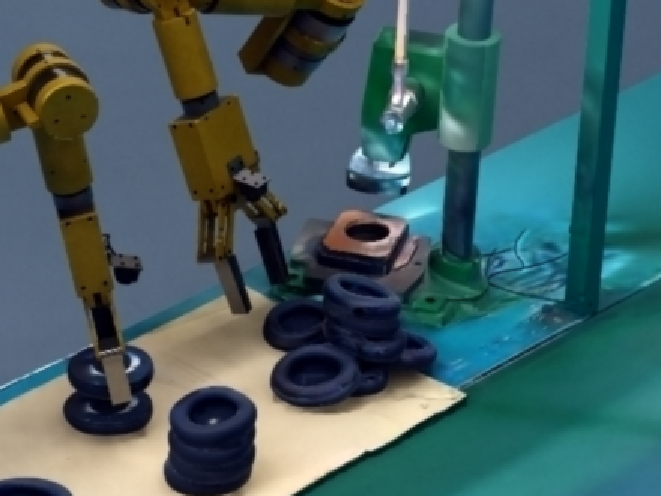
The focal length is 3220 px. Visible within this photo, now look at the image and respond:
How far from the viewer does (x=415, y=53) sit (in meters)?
3.630

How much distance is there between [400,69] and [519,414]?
402 millimetres

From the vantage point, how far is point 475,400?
11.762 feet

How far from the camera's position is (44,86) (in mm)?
3198

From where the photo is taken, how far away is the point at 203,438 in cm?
333.4

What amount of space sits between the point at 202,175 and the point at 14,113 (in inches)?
14.81

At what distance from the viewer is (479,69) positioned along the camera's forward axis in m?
3.599

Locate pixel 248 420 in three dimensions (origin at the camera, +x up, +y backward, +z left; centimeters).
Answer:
(-18.0, -336.2, 8.5)

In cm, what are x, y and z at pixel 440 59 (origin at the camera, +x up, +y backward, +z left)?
(21.2, -362.5, -12.4)

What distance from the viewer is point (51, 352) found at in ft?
16.503

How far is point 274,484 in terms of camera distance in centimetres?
340.2

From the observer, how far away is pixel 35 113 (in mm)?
3206

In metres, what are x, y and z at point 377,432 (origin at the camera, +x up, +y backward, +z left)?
(-0.200, -3.503, -0.051)

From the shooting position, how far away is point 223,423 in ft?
10.978
